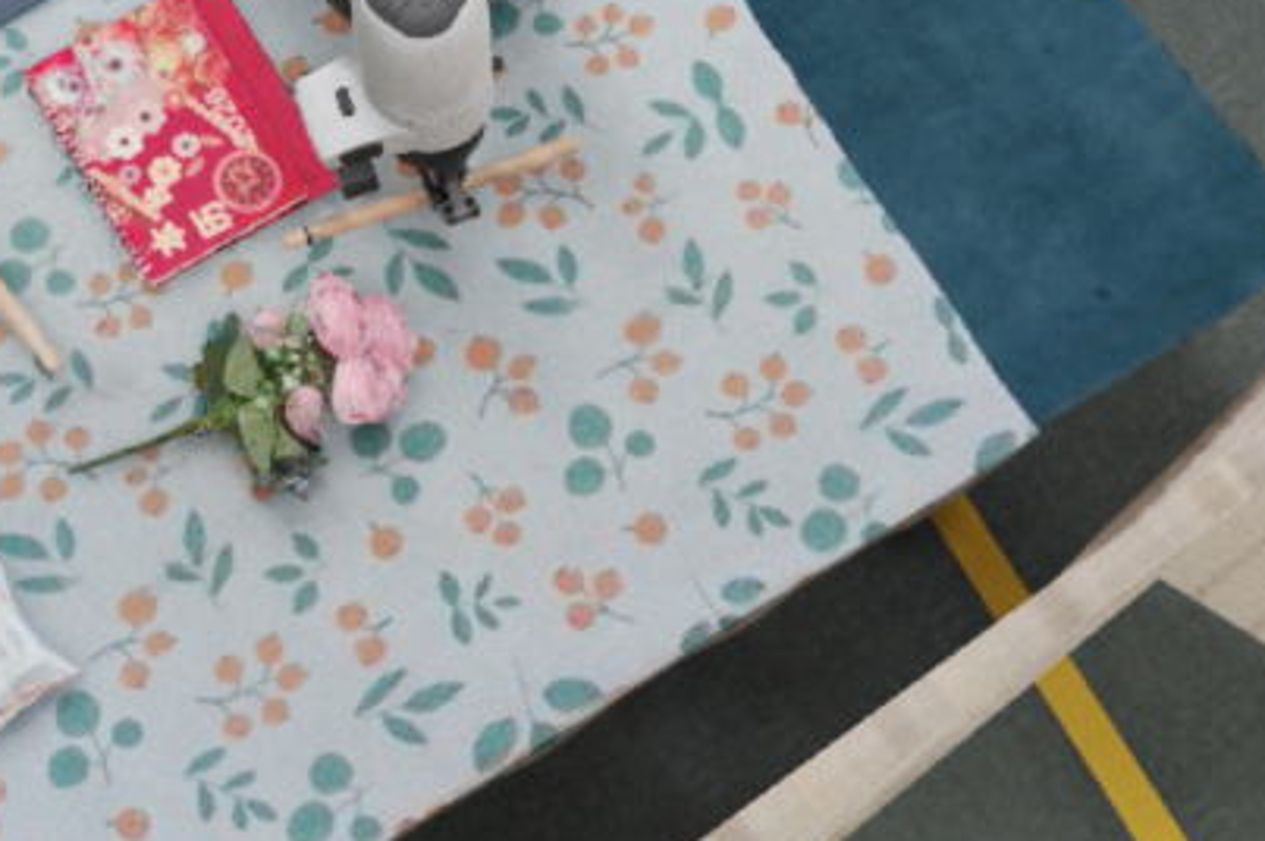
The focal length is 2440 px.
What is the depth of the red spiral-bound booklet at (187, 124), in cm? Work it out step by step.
Actual size ~ 17.6 cm
Edges: (85, 182), (279, 73)
Apparent size = sqrt((279 - 85)**2 + (182 - 73)**2) = 223 px
Distance = focal length * actual size / apparent size = 2440 * 17.6 / 223 = 192.6 cm
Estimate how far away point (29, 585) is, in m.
1.821
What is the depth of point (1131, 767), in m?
2.520
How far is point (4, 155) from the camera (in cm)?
192.2
